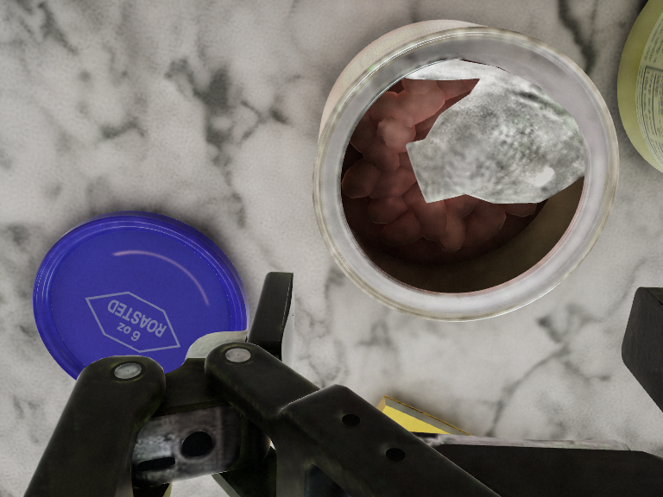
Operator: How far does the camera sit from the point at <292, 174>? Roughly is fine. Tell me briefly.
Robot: 23 centimetres, roughly.
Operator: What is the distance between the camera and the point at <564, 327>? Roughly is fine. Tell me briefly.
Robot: 26 centimetres, roughly.
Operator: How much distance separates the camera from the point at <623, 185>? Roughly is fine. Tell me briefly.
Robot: The camera is 23 centimetres from the point at <623, 185>.
